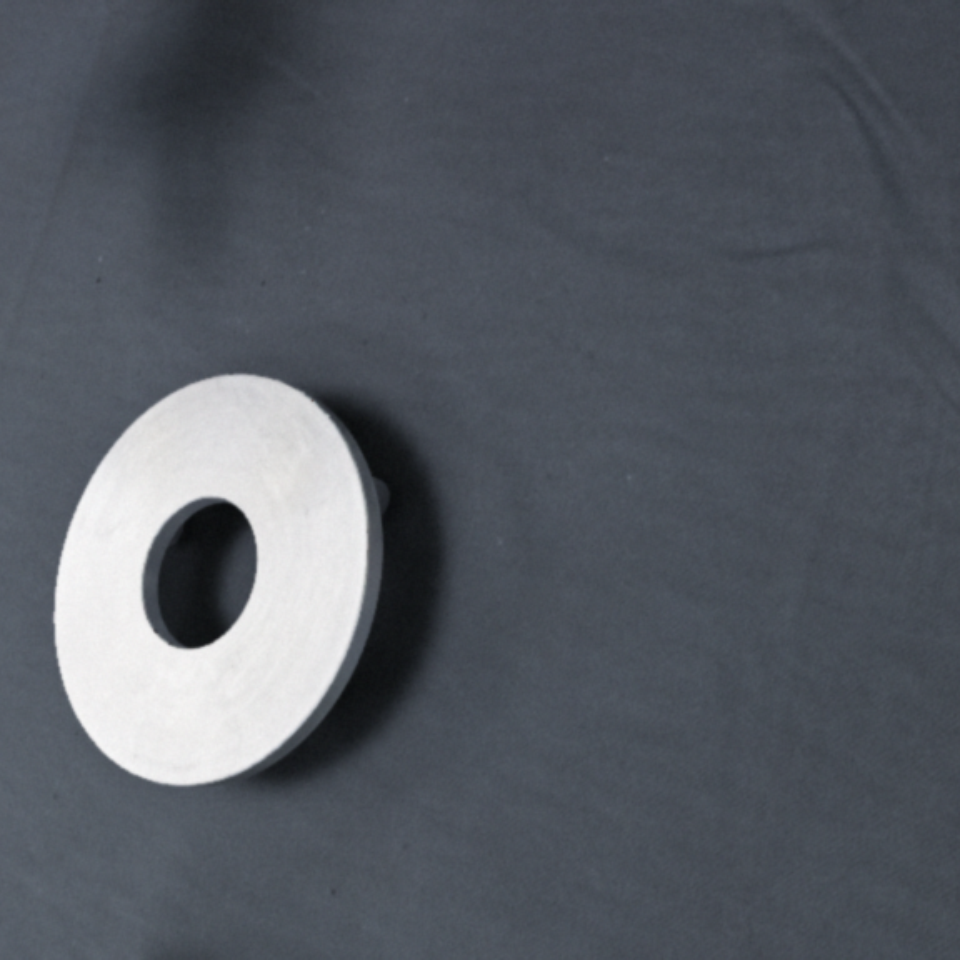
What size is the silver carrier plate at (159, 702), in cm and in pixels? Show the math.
True span ≈ 13.5 cm
Opposite edges: (152, 781), (285, 383)
Span in the image = √((285 − 152)² + (781 − 383)²) = 420 px
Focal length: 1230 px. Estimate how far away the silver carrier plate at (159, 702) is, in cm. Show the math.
Distance = focal length × true span / span in the image = 1230 × 13.5 / 420 = 39.5 cm
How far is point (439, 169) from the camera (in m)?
0.434
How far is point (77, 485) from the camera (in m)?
0.501
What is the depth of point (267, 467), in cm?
39.8
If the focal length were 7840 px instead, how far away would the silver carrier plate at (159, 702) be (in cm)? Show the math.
Distance = focal length × true span / span in the image = 7840 × 13.5 / 420 = 252.0 cm
